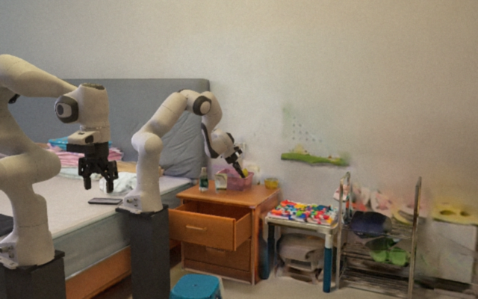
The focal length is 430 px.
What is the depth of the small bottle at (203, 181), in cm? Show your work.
Actual size ≈ 15.1 cm
Opposite edges: (203, 167), (203, 192)
Size in the image = 192 − 167 = 25 px
Depth = focal length × actual size ÷ size in the image = 430 × 15.1 ÷ 25 = 259.7 cm
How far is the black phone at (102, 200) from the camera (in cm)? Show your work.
Actual size ≈ 17.5 cm
Opposite edges: (88, 200), (120, 202)
Size in the image = √((120 − 88)² + (202 − 200)²) = 32 px
Depth = focal length × actual size ÷ size in the image = 430 × 17.5 ÷ 32 = 235.2 cm
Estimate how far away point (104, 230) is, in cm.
210.7
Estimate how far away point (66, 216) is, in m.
2.078
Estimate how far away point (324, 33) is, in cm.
246.9
